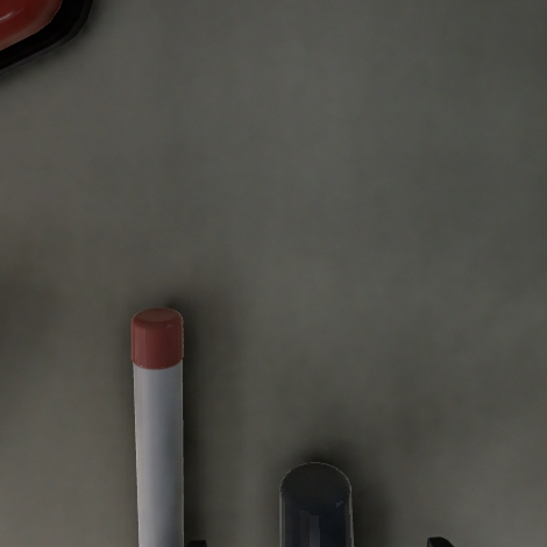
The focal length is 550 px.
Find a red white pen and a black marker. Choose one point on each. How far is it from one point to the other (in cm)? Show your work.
Red white pen: at (157, 350), depth ~ 9.2 cm
Black marker: at (320, 526), depth ~ 9.3 cm
Difference in the image plane ~ 4.1 cm
Depth difference = 9.3 - 9.2 = 0.1 cm
Total distance = sqrt(difference in the image plane**2 + depth difference**2) = sqrt(4.1**2 + 0.1**2) = 4.1 cm
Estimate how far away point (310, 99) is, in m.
0.091
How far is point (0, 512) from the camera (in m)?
0.114
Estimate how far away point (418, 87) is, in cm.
9.0
